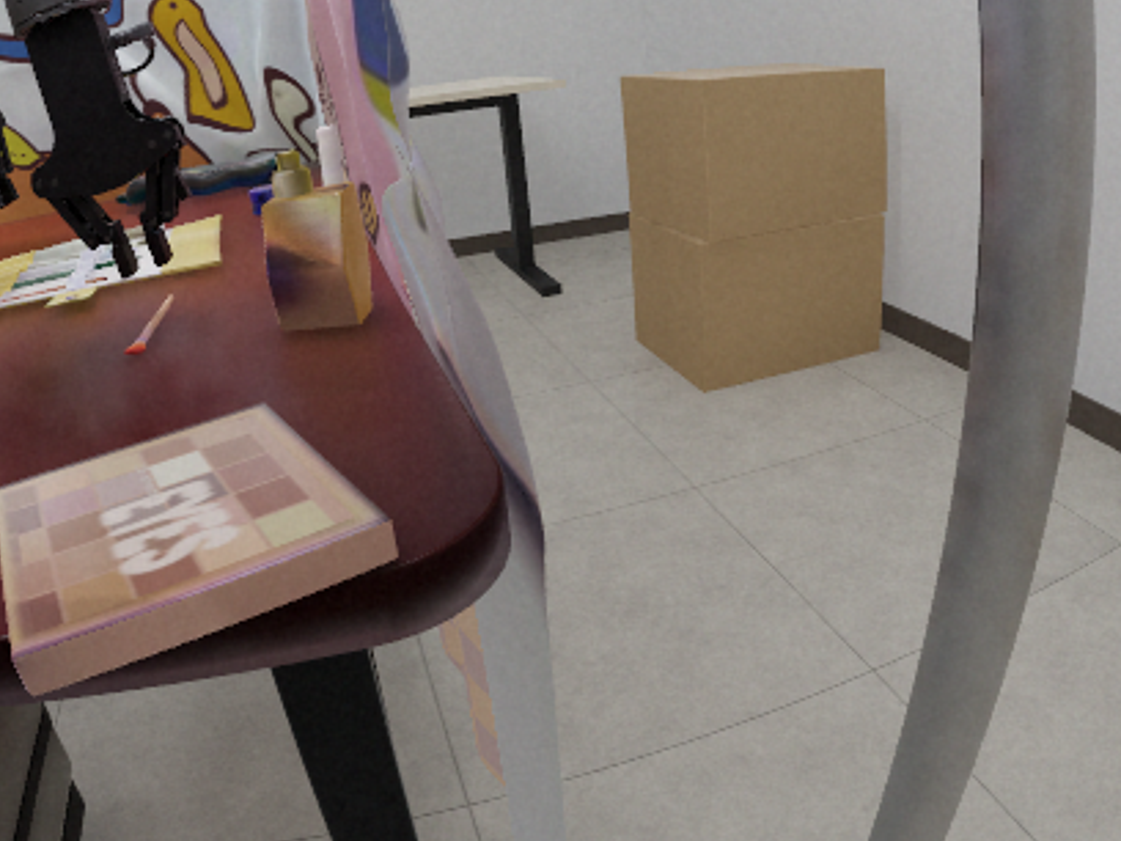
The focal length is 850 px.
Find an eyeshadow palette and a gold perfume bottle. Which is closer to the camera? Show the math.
Eyeshadow palette: pixel (149, 570), depth: about 20.2 cm
Gold perfume bottle: pixel (317, 254), depth: about 40.5 cm
Comparison: 20.2 < 40.5
Answer: eyeshadow palette
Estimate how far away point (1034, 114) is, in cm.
11.7
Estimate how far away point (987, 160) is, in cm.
12.9
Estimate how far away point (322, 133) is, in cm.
57.9
